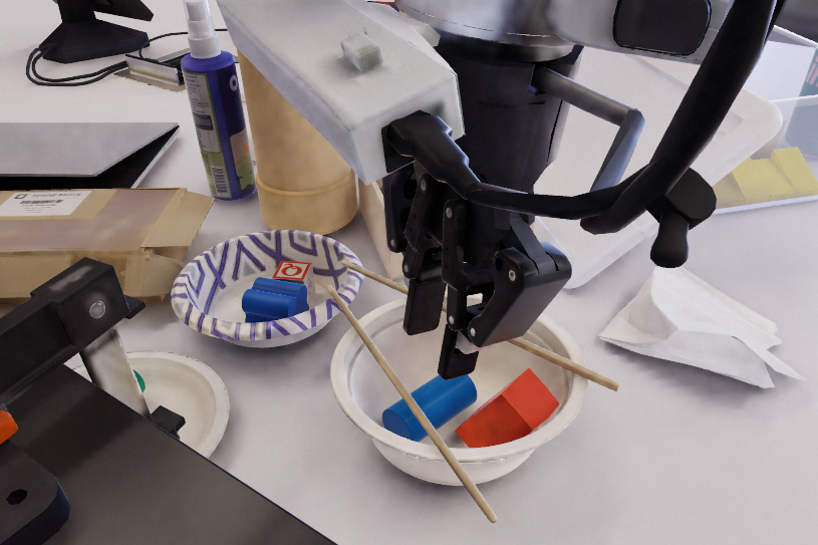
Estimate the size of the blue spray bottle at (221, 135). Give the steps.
True span ≈ 15.5 cm
Opposite edges: (202, 39), (235, 200)
Apparent span = sqrt((235 - 202)^2 + (200 - 39)^2) = 164 px
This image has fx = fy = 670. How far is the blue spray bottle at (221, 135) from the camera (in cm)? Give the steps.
Depth = focal length * true span / apparent span = 670 * 15.5 / 164 = 63.3 cm
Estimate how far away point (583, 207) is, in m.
0.141
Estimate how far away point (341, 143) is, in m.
0.207
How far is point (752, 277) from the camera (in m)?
0.570
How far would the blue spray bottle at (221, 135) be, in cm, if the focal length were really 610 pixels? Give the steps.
Depth = focal length * true span / apparent span = 610 * 15.5 / 164 = 57.7 cm
